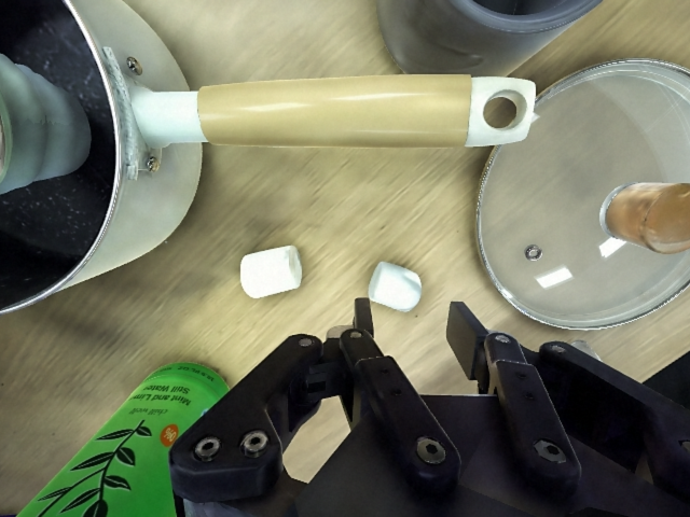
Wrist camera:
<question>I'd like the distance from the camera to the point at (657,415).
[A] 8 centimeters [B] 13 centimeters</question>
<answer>[A]</answer>
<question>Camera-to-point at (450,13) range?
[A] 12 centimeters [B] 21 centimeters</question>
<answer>[A]</answer>
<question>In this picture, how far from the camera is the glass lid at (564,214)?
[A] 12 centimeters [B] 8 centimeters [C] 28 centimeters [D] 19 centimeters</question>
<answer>[D]</answer>
